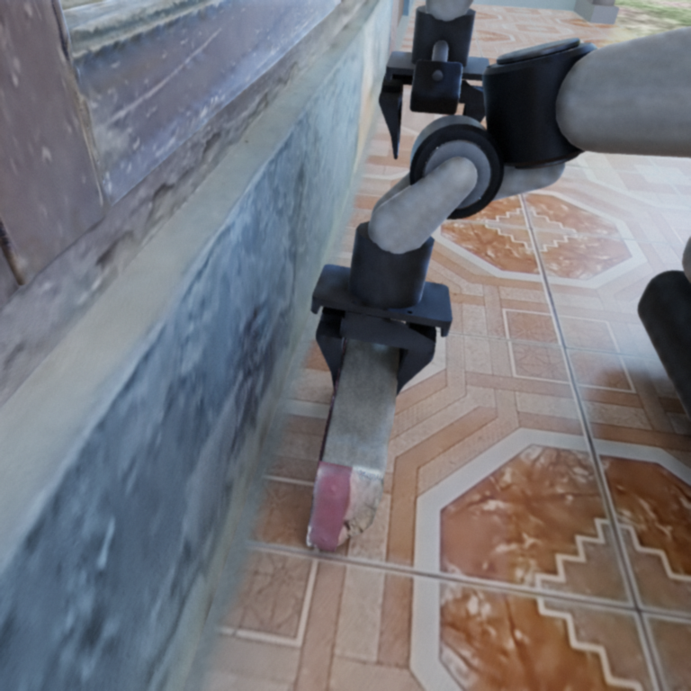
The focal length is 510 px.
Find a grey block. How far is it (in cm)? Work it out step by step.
Pixel: (362, 408)
Edges: (322, 441), (387, 453)
Size in pixels = sqrt((387 - 322)^2 + (453 - 441)^2) = 66 px
True size: about 4.8 cm
Distance = focal length * true size / size in pixels = 510 * 4.8 / 66 = 37.1 cm
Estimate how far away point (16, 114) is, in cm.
17.7
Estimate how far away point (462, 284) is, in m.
0.69
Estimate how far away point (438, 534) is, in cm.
41.0
